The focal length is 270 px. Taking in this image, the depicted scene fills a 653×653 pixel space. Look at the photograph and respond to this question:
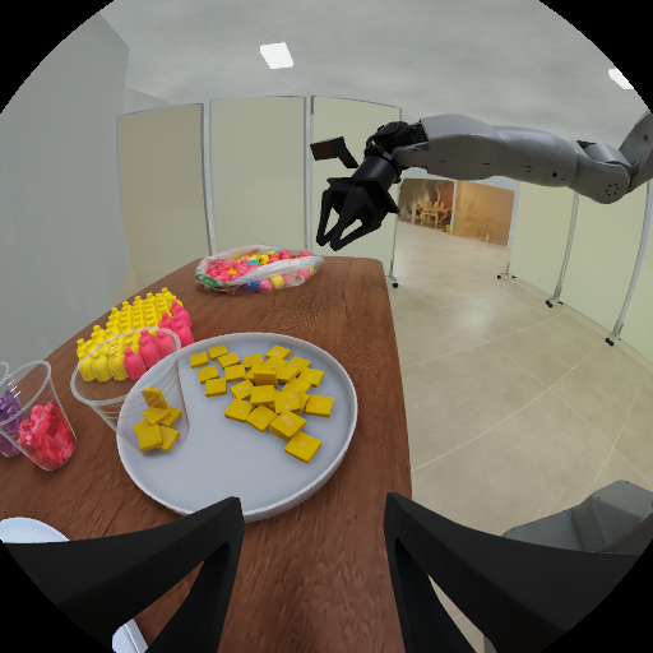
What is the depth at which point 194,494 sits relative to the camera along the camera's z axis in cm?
15.5

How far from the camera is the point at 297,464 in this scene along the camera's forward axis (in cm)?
18.7

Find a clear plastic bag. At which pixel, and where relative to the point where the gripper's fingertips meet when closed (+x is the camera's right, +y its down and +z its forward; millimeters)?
(272,273), offset (-105, -163, 460)

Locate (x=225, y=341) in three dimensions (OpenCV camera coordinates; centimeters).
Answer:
(-12.9, 1.9, 32.4)

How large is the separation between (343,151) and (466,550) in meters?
0.355

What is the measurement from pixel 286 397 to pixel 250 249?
0.566 m

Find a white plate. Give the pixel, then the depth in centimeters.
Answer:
[263, 469], 18.1 centimeters

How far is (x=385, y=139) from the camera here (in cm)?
33.0

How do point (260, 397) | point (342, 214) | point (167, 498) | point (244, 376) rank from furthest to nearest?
point (342, 214) → point (244, 376) → point (260, 397) → point (167, 498)

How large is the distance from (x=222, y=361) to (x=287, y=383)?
88 millimetres

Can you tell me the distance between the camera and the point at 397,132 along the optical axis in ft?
1.059

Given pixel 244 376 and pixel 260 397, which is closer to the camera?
pixel 260 397

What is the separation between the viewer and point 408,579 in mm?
42

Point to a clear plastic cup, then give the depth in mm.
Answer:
[144, 397], 143 mm

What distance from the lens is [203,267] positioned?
21.75 inches

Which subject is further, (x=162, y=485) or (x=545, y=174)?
(x=545, y=174)

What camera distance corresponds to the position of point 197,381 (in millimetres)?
267

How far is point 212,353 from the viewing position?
0.306 m

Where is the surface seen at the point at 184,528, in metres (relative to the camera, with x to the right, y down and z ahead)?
(-0.029, 0.041, 0.038)

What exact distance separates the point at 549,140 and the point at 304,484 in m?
0.557
